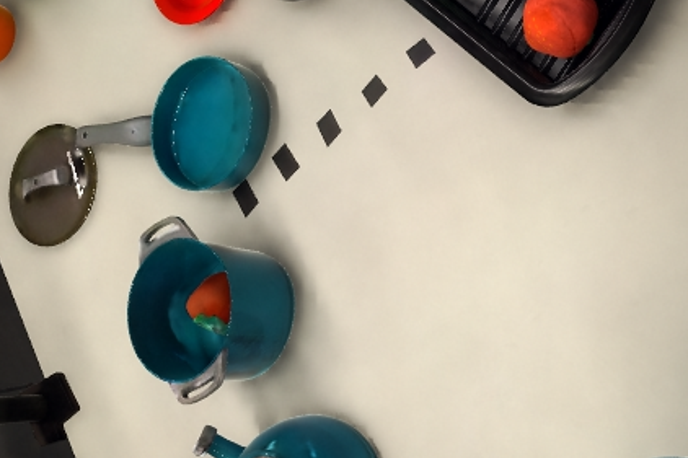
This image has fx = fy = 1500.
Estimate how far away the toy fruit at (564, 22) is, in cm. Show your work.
Actual size ≈ 5.1 cm
Opposite edges: (523, 22), (596, 22)
Size in the image = 596 − 523 = 73 px
Distance = focal length × actual size ÷ size in the image = 1500 × 5.1 ÷ 73 = 104.8 cm
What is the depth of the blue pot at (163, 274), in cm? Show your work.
Actual size ≈ 13.3 cm
Opposite edges: (130, 288), (280, 353)
Size in the image = √((280 − 130)² + (353 − 288)²) = 163 px
Distance = focal length × actual size ÷ size in the image = 1500 × 13.3 ÷ 163 = 122.4 cm
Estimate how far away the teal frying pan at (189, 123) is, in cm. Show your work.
Actual size ≈ 10.2 cm
Opposite edges: (159, 167), (204, 57)
Size in the image = √((204 − 159)² + (167 − 57)²) = 119 px
Distance = focal length × actual size ÷ size in the image = 1500 × 10.2 ÷ 119 = 128.6 cm
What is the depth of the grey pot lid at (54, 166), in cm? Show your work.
Actual size ≈ 11.3 cm
Opposite edges: (45, 245), (60, 124)
Size in the image = √((60 − 45)² + (245 − 124)²) = 122 px
Distance = focal length × actual size ÷ size in the image = 1500 × 11.3 ÷ 122 = 138.9 cm
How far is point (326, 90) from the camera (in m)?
1.215
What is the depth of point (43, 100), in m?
1.411
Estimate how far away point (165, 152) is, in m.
1.296
